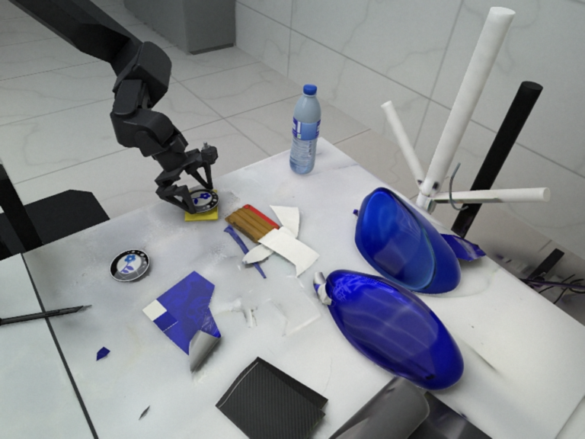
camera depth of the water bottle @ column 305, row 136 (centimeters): 94
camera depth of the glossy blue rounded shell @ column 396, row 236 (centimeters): 79
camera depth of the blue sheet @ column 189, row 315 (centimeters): 70
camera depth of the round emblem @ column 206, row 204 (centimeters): 89
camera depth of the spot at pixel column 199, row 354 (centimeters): 64
